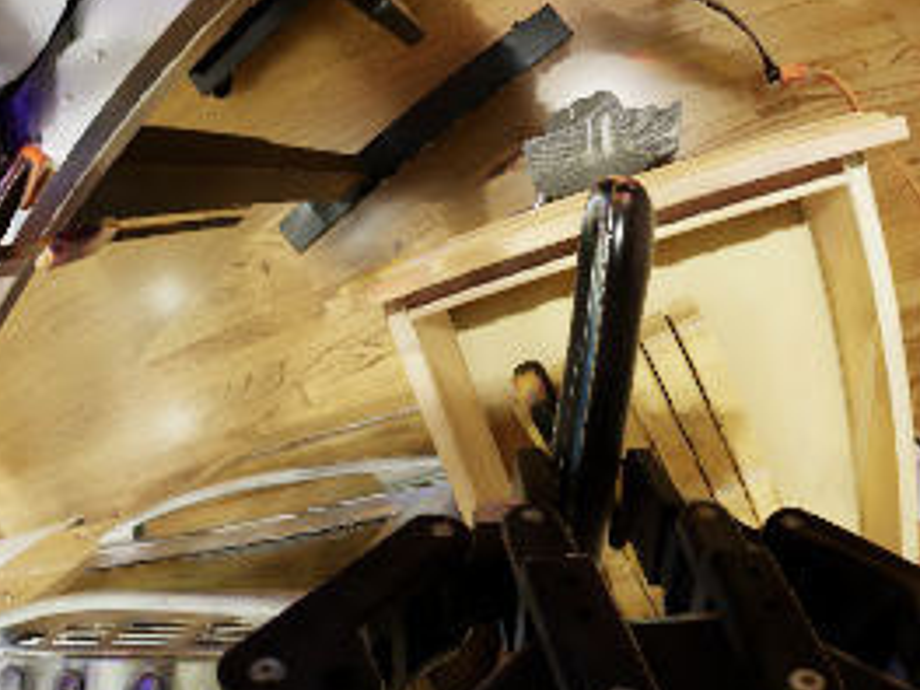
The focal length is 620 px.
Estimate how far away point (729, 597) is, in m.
0.087
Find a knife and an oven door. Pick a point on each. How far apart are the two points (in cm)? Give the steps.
Knife: at (592, 432), depth ≈ 14.8 cm
Oven door: at (285, 474), depth ≈ 75.4 cm
Gap in the image plane ≈ 29.5 cm
Depth gap = 75.4 - 14.8 = 60.6 cm
Distance = √(gap in the image plane² + depth gap²) = √(29.5² + 60.6²) = 67.4 cm
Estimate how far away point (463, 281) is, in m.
0.346
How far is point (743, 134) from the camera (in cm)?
103.4
